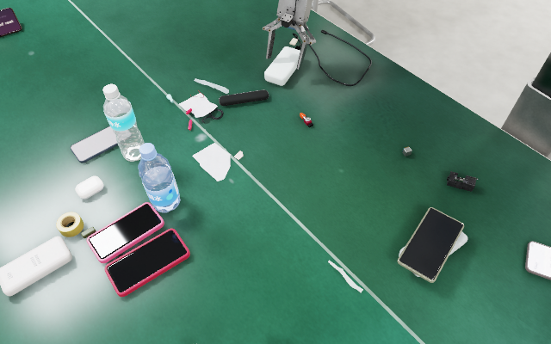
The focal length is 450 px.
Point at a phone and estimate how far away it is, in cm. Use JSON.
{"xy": [426, 245], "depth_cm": 94.2}
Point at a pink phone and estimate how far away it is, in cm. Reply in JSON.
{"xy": [108, 242], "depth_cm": 98.2}
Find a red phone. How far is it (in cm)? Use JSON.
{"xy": [144, 257], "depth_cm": 95.8}
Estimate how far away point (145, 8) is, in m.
1.561
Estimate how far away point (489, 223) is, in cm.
102.4
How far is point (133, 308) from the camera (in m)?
0.904
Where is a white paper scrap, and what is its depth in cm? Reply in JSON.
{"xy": [217, 168], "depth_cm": 112.2}
